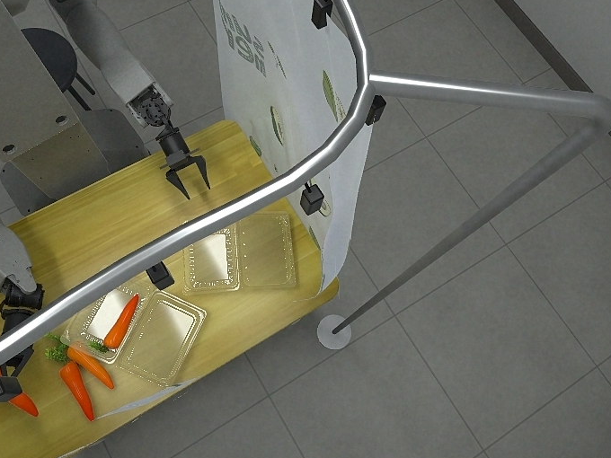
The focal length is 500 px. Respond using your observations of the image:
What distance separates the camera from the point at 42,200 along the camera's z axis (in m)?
1.684

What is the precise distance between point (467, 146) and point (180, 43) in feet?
4.735

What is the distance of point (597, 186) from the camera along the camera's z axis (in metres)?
2.339

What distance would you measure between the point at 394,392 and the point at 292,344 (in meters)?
0.442

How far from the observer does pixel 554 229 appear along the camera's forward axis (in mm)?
2253

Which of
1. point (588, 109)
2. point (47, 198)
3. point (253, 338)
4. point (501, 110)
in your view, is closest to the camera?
point (588, 109)

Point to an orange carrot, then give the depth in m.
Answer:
(101,374), 1.183 m

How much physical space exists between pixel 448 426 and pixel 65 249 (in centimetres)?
152.8

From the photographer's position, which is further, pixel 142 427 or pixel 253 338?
pixel 142 427

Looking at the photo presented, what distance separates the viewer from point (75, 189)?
1.417 meters

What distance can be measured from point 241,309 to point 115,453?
971 mm

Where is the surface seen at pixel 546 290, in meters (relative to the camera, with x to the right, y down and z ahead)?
(1.025, 0.262, 2.161)

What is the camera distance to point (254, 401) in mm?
1918

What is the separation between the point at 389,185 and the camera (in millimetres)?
2248

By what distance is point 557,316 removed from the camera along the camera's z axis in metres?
2.130

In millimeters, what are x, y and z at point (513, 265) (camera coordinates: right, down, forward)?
(894, 157, 2183)

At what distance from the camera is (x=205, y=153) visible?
1.413 meters

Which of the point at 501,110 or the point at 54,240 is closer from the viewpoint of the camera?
the point at 54,240
